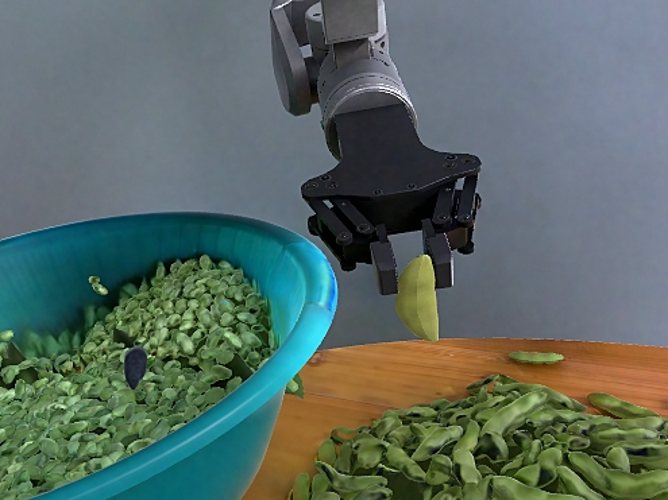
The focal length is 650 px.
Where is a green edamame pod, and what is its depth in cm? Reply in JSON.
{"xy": [414, 306], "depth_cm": 28.5}
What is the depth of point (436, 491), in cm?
37.3
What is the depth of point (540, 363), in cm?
54.5
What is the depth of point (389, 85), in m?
0.388
